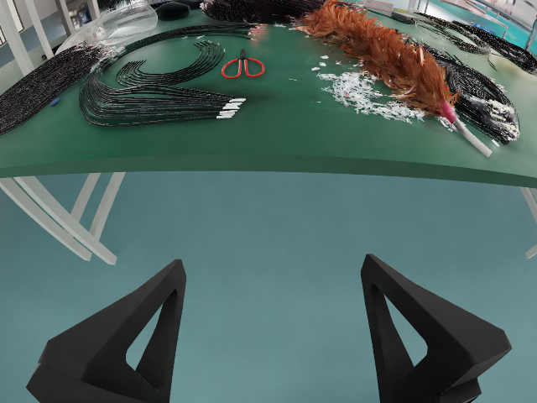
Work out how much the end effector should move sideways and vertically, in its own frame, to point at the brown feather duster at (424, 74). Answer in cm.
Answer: 25 cm right / 9 cm up
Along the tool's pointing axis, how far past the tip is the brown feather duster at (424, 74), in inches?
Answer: 12 in
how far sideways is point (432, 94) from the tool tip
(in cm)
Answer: 27 cm right
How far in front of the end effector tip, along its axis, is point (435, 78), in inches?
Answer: 12 in
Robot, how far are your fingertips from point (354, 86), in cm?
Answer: 36 cm
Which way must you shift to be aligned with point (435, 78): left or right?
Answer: right
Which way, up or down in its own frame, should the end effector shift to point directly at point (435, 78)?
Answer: up
